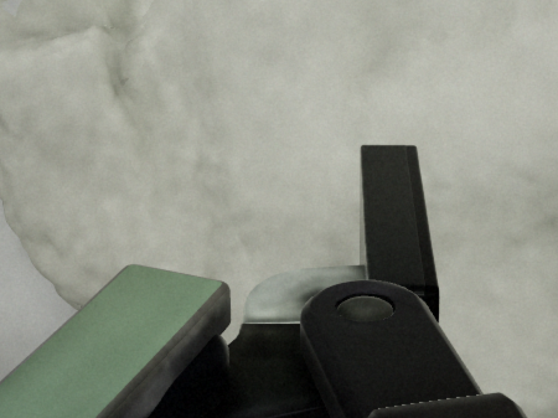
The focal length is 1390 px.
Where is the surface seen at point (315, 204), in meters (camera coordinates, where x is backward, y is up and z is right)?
(-0.226, 0.001, 0.006)

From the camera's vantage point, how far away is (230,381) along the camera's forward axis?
12.0 centimetres

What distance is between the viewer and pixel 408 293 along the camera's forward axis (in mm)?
126

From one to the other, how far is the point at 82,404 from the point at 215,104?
12.9cm

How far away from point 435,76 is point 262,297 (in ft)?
0.286

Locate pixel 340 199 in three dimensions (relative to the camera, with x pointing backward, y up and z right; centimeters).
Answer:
(-22.3, 0.2, 1.0)

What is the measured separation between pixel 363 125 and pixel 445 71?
1.6cm

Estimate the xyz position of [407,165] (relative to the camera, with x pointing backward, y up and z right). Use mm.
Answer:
(-157, 5, 15)

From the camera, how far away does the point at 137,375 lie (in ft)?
0.356

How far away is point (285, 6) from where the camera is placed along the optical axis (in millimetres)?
220

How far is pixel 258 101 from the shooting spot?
0.226m

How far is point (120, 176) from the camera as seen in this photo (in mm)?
230

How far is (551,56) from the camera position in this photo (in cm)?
20.5

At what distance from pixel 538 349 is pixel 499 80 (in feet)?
0.145

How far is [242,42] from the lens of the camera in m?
0.224

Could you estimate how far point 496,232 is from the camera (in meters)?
0.218
